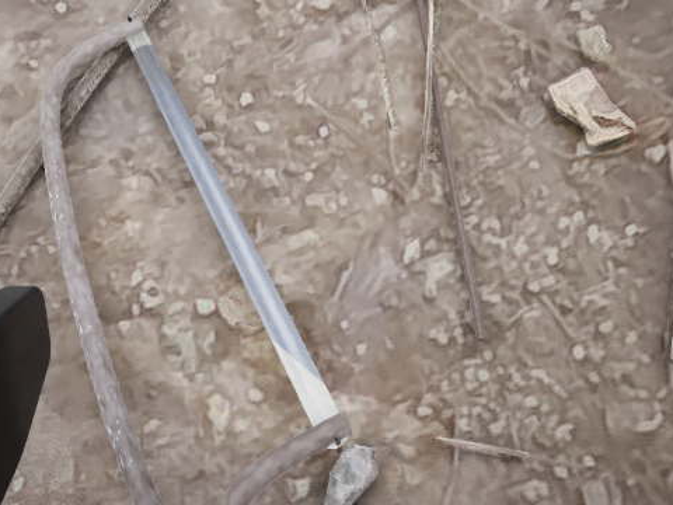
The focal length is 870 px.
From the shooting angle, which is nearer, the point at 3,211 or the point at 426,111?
the point at 3,211

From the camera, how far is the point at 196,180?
0.449 meters

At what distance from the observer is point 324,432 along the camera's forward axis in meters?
0.355

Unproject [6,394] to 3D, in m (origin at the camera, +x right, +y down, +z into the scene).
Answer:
(-0.037, 0.016, 0.096)

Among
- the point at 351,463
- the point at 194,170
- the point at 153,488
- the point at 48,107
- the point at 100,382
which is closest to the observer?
the point at 153,488

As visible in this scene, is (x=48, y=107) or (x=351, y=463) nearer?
(x=351, y=463)

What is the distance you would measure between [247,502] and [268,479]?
12mm

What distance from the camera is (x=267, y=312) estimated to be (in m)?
0.398

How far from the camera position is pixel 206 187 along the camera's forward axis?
0.445 meters

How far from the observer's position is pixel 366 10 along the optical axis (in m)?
0.554

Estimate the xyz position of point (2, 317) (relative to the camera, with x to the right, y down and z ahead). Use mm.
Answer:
(-37, 7, 95)

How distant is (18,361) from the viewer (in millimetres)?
99

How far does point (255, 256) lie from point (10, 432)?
32.0 cm

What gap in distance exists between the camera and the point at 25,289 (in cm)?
10.5

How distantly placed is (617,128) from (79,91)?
316 mm

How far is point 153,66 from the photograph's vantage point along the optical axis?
1.653 ft

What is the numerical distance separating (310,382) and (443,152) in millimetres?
187
